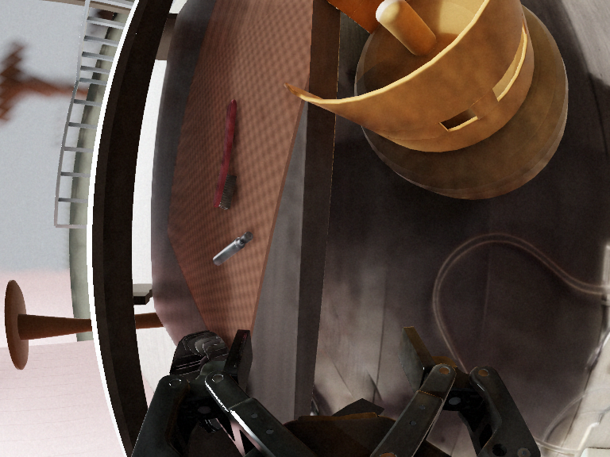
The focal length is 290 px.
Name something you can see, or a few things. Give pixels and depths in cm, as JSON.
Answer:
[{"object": "orange gas bottle", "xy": [484, 112], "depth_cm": 16.3}, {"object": "red handled brush", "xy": [225, 191], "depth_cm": 30.2}, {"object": "small silver cylinder", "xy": [225, 252], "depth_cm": 30.8}]

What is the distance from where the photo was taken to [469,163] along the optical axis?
0.221 meters

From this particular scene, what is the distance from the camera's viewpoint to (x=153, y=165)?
0.618 m

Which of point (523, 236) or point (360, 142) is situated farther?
point (360, 142)

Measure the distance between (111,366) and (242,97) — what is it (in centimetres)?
29.8

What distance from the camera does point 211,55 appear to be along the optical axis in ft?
1.260

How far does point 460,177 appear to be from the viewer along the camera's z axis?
0.774 feet

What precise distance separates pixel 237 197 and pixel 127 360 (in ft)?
0.712

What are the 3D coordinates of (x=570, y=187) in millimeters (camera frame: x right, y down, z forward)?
(347, -53, 267)

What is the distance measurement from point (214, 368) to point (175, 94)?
22.29 inches

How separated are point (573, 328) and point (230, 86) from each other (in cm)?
55.1

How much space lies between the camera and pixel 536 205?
1.002 ft

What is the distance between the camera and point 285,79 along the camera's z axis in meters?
0.250

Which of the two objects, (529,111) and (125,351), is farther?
(125,351)

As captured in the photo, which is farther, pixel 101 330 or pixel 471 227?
pixel 471 227

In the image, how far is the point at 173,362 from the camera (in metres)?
0.329

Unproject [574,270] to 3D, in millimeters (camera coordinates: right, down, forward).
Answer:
(349, 54, 261)

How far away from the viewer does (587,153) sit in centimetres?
24.5
